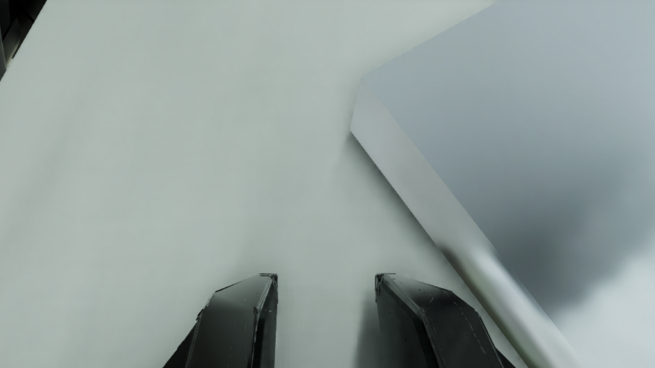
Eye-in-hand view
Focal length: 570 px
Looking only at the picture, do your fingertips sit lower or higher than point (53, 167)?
lower

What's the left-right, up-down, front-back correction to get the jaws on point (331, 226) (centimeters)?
right 0.2 cm / up 0.3 cm / forward 1.7 cm

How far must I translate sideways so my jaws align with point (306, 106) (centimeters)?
left 0.3 cm

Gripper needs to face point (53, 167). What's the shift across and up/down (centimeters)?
left 5.7 cm / up 1.3 cm

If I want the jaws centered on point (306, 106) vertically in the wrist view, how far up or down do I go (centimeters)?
up 2.2 cm

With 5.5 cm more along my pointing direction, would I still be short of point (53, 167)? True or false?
false

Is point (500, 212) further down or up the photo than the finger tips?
up

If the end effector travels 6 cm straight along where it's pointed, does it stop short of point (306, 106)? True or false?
false

